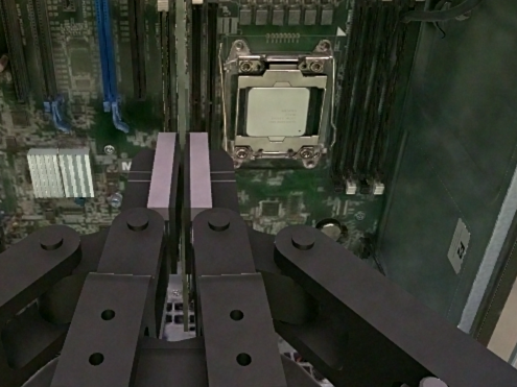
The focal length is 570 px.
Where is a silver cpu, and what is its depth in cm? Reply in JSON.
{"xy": [275, 117], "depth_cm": 39.4}
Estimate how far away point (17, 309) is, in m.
0.111
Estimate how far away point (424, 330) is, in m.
0.102
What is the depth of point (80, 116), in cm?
40.1
